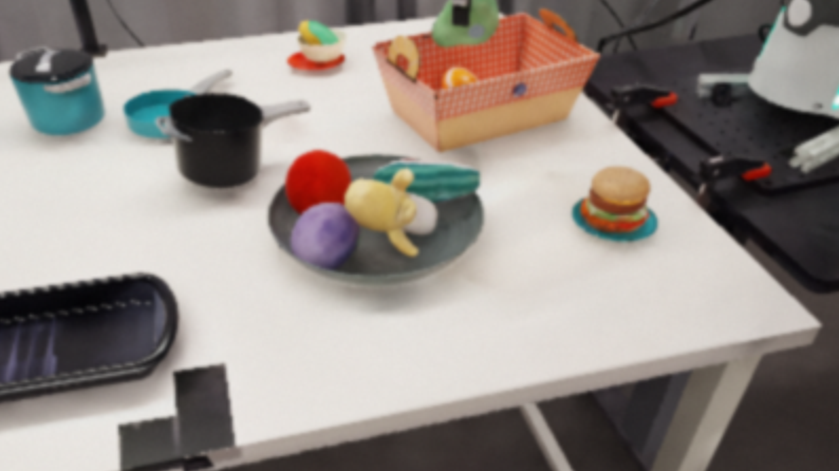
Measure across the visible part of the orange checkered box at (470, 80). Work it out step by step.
Actual size ≈ 28.8 cm
Edges: (389, 102), (589, 49)
Apparent size = √((589 - 389)² + (102 - 49)²) = 207 px
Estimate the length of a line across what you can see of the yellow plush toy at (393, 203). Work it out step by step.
Actual size ≈ 7.1 cm
Edges: (377, 229), (412, 175)
Apparent size = √((412 - 377)² + (229 - 175)²) = 64 px
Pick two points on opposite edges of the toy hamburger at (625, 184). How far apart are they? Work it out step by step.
Actual size ≈ 6.5 cm
Edges: (592, 184), (650, 184)
Apparent size = 650 - 592 = 58 px
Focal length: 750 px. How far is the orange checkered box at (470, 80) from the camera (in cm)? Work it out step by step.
Depth = focal length × actual size / apparent size = 750 × 28.8 / 207 = 104.3 cm
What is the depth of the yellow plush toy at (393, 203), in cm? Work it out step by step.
Depth = focal length × actual size / apparent size = 750 × 7.1 / 64 = 83.2 cm
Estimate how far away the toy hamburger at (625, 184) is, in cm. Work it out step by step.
Depth = focal length × actual size / apparent size = 750 × 6.5 / 58 = 84.1 cm
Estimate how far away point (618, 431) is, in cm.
155.1
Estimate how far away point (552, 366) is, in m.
0.73
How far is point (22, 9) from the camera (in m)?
1.66
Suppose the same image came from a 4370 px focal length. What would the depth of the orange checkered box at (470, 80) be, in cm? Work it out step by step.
Depth = focal length × actual size / apparent size = 4370 × 28.8 / 207 = 608.0 cm
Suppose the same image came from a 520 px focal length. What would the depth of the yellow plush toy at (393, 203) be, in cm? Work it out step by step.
Depth = focal length × actual size / apparent size = 520 × 7.1 / 64 = 57.7 cm
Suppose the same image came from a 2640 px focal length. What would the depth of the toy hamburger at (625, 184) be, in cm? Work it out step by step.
Depth = focal length × actual size / apparent size = 2640 × 6.5 / 58 = 295.9 cm
